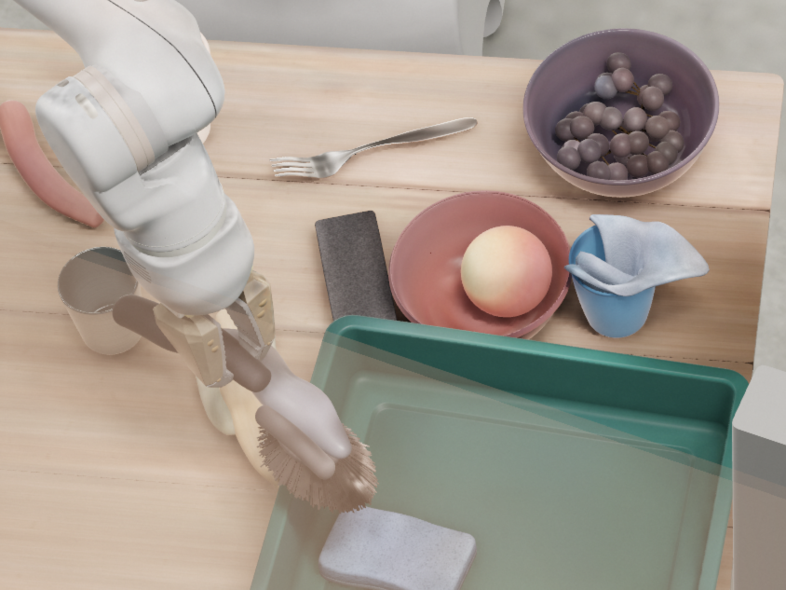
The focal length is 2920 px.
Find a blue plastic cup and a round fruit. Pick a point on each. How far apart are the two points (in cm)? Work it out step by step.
Blue plastic cup: pixel (612, 308), depth: about 231.1 cm
Round fruit: pixel (494, 267), depth: about 233.3 cm
Offset in the image plane: about 9.9 cm
Depth offset = 233.3 - 231.1 = 2.2 cm
Distance = sqrt(offset in the image plane^2 + depth offset^2) = sqrt(9.9^2 + 2.2^2) = 10.1 cm
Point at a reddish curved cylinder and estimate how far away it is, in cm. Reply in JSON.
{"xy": [16, 127], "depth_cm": 249.9}
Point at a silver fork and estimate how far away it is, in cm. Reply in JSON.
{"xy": [323, 166], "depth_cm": 248.1}
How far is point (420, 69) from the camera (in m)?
2.536
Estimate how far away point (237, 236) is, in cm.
208.2
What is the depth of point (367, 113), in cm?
251.3
